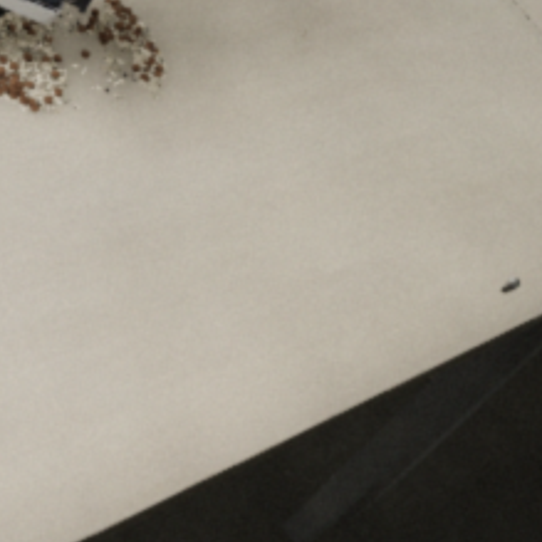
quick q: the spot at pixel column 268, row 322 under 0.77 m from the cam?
Nope

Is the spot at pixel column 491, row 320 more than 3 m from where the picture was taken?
Nope

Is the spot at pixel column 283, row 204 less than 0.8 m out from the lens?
Nope

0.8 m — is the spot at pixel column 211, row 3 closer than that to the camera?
Nope

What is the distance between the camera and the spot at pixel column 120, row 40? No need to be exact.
Roughly 1.3 m

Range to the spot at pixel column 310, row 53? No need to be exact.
Roughly 1.5 m

